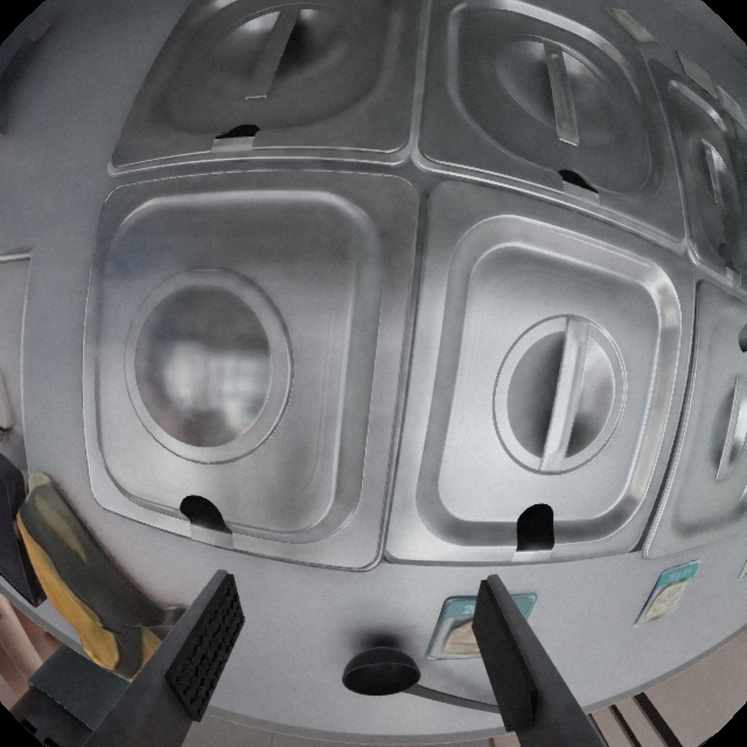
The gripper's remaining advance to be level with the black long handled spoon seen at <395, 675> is 3.4 cm.
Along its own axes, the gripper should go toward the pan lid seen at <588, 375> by 11.4 cm to the right and 7.5 cm up.
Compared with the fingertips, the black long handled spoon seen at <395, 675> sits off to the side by 1.8 cm to the right.
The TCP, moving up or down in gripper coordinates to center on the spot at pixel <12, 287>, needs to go 13.9 cm up.
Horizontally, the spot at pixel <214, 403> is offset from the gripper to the left.
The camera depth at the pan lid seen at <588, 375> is 14.9 cm.
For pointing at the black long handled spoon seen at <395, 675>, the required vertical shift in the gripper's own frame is down.
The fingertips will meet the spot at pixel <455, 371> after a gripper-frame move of 4.0 cm to the right, 7.8 cm up and 4.9 cm forward.
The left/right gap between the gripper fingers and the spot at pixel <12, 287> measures 25.6 cm to the left.
